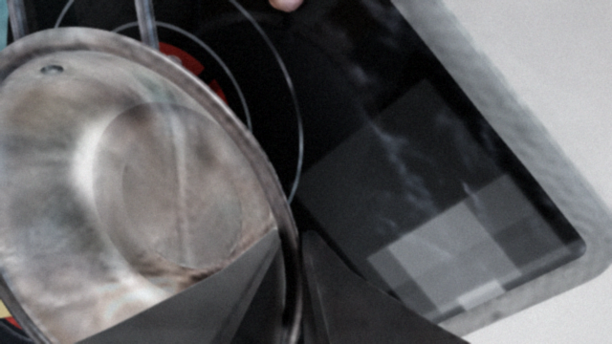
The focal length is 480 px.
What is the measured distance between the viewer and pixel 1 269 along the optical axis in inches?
5.24

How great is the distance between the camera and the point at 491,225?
0.120 meters

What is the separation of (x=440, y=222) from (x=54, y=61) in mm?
102

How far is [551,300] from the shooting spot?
0.413 feet

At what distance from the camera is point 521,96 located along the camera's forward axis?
11.2cm

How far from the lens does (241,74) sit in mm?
131

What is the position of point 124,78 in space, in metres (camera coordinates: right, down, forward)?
(-0.046, -0.024, 0.122)

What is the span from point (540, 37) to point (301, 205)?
0.243ft

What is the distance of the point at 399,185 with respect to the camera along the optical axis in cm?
12.5

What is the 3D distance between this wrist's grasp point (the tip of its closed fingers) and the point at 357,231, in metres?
0.031

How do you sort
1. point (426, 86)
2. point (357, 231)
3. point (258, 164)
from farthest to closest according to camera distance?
point (357, 231)
point (426, 86)
point (258, 164)

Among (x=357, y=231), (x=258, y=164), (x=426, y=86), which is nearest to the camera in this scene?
(x=258, y=164)

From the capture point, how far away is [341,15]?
0.116 metres

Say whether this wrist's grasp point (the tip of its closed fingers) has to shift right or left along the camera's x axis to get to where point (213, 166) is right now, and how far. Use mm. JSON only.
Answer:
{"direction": "left", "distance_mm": 22}

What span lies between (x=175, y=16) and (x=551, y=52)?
0.096 meters

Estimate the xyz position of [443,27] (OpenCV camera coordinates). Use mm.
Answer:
(31, -33, 108)

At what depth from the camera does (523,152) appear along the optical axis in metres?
0.111

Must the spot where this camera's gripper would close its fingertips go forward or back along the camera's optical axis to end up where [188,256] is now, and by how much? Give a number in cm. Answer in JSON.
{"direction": "forward", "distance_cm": 3.3}

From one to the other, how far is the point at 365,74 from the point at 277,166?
1.46 inches

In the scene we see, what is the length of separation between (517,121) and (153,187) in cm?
9.9

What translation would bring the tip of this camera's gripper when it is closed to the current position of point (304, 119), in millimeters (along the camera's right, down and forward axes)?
(3, -31, 20)

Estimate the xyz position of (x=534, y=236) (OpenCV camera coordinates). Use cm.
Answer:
(5.6, 1.6, 11.8)

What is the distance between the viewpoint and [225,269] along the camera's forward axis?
0.068 m

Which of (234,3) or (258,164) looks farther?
(234,3)

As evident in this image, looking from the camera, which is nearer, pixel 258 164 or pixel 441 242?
pixel 258 164

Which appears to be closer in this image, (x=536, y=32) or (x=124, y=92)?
(x=536, y=32)
